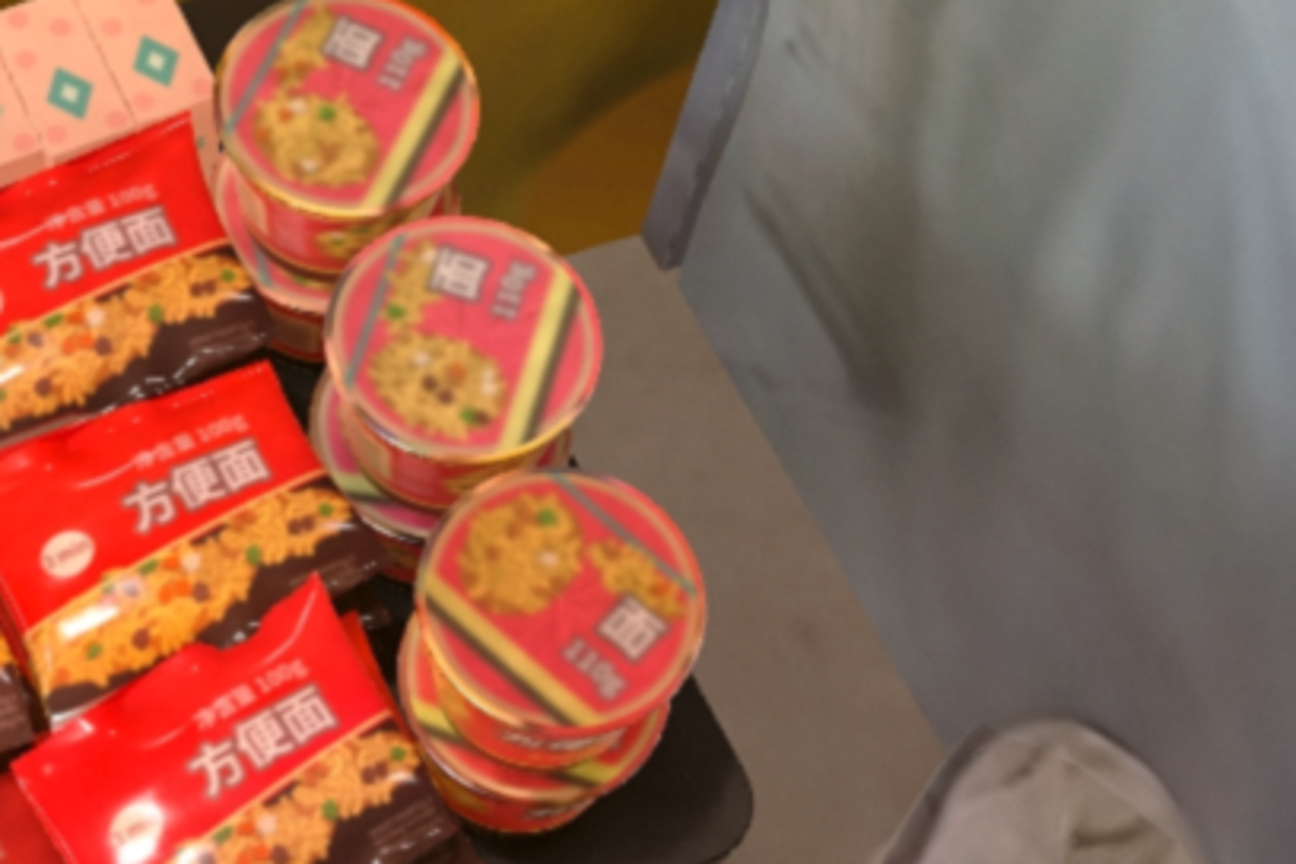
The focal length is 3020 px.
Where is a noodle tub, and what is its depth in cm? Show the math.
Position in the image: (516, 608)
Edge pixels: (526, 467), (598, 755)
Apparent span = √((598 − 526)² + (755 − 467)²) = 297 px
Actual span ≈ 14.4 cm
Depth = focal length × actual span ÷ apparent span = 3020 × 14.4 ÷ 297 = 146.4 cm
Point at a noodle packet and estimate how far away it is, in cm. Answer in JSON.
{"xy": [179, 833], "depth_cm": 142.9}
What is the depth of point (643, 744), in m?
1.51
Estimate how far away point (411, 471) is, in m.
1.50
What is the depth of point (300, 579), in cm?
150.6
